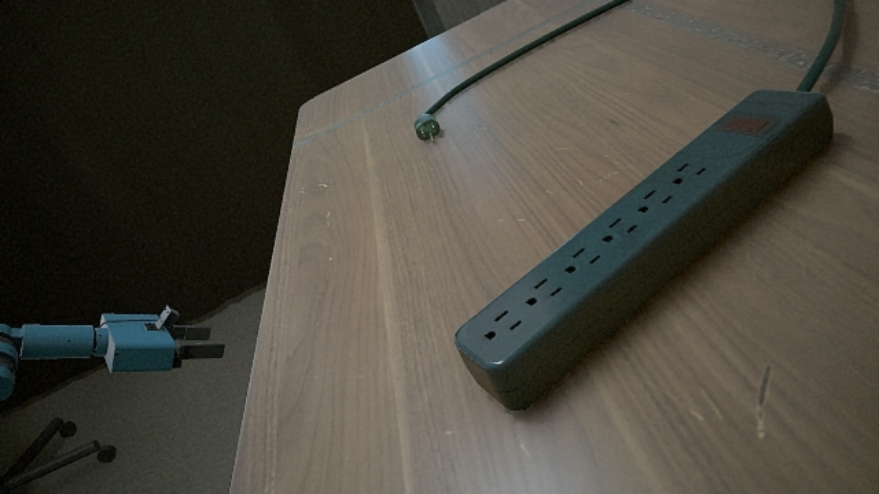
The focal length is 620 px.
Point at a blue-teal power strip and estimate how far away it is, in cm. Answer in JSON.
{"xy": [547, 308], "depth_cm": 31.2}
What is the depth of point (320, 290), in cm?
50.1
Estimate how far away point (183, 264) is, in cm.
242.9
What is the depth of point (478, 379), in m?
0.32
